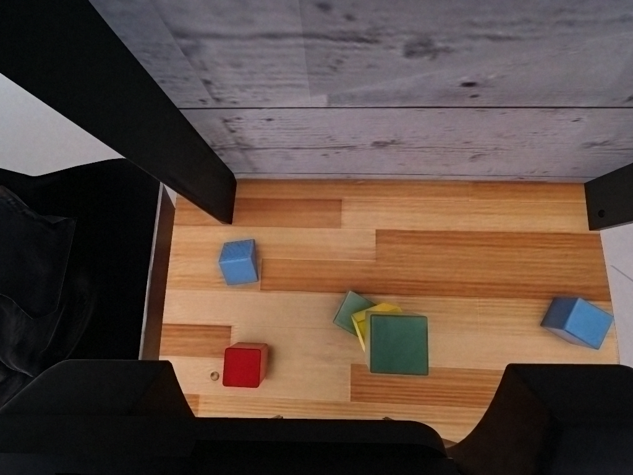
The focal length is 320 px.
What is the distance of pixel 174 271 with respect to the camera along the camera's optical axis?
11.64 inches

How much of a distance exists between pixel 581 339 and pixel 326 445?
0.957 feet

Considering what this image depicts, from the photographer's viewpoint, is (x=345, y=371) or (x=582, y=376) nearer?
(x=582, y=376)

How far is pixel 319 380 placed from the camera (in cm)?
27.4

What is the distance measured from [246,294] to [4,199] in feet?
0.80

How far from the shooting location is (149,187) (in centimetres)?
55.9

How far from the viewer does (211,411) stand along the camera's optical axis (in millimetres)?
274

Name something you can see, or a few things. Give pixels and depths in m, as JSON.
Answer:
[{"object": "blue cube", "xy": [575, 328], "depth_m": 0.242}, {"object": "blue triangular block", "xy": [243, 268], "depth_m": 0.278}, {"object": "red cube", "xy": [243, 356], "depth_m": 0.251}, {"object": "green cube", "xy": [392, 330], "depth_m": 0.161}]

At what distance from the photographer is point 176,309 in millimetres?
290

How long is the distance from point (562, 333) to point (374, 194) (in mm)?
188

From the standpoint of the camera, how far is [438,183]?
296 mm

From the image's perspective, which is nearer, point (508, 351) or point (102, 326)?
point (508, 351)

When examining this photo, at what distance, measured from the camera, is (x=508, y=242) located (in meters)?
0.28

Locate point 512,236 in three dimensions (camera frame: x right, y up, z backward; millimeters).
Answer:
(177, 1, -285)

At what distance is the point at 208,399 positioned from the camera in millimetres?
276

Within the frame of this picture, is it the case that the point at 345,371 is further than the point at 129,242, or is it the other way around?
the point at 129,242

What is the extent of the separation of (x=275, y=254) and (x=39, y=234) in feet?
0.72

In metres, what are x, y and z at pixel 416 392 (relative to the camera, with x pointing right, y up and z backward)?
(0.085, -0.131, -0.268)
